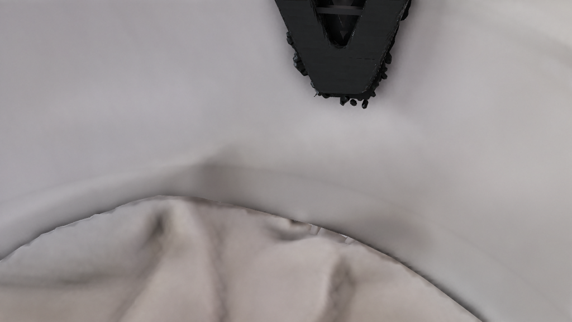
Looking through the camera, point x=310, y=260 is about 33.3 centimetres away.
The distance between the camera and point x=247, y=269 comes out to 33.6 centimetres.
The camera depth at point x=156, y=311 is 33.0 centimetres.
The segment joining point x=310, y=260 and point x=361, y=142 has a length of 3.8 centimetres.
From where the picture was taken, point x=47, y=263 is about 34.2 centimetres away.
Point x=467, y=59 has a depth from the camera of 30.2 centimetres.
From the viewpoint of this photo, point x=361, y=142 is 33.0 centimetres away.
